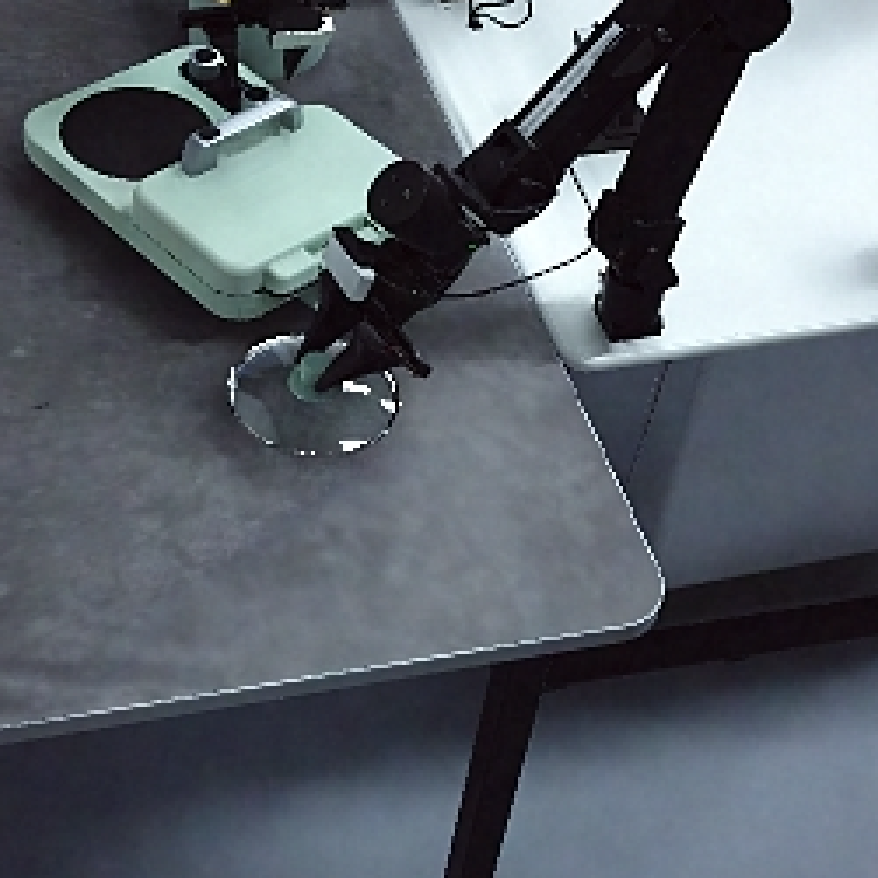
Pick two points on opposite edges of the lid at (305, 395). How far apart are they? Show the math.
True span ~ 15.6 cm
Opposite edges: (228, 395), (397, 395)
Apparent span = 397 - 228 = 169 px
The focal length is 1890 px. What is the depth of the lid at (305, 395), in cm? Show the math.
Depth = focal length * true span / apparent span = 1890 * 15.6 / 169 = 174.5 cm
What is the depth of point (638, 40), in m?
1.583
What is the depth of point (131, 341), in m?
1.790
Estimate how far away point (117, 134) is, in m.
1.929
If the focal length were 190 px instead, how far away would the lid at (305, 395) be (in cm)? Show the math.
Depth = focal length * true span / apparent span = 190 * 15.6 / 169 = 17.5 cm
